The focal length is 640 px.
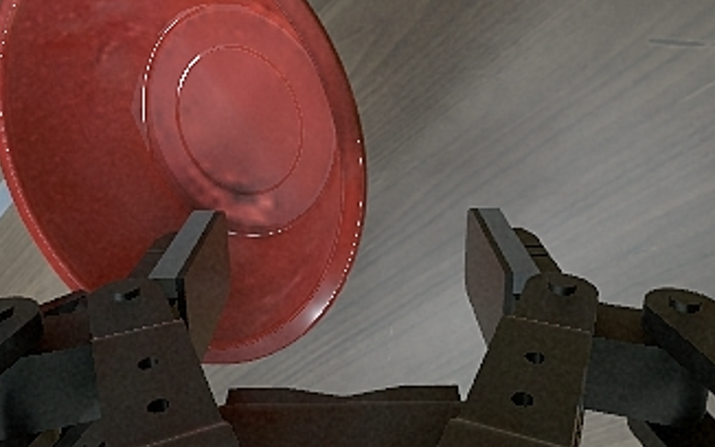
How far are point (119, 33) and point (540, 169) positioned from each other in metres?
0.203

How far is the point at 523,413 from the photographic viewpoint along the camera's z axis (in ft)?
0.240

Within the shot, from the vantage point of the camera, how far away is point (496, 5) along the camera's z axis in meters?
0.296

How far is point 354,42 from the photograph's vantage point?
336 millimetres

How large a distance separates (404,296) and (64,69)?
8.52 inches

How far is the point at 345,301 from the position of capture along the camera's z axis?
399mm

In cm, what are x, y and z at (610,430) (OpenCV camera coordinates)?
(13.4, 10.8, 34.7)

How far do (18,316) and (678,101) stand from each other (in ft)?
0.884

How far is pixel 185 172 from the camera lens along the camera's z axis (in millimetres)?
285

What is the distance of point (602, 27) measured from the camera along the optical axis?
0.916 ft

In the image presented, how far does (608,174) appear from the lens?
30.1cm

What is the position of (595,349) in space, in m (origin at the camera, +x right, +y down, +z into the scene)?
(0.039, 0.020, 0.106)

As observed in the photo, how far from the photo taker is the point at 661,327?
0.332ft

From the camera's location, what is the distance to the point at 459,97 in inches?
12.63

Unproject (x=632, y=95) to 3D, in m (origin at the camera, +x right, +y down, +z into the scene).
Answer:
(0.125, -0.059, 0.284)
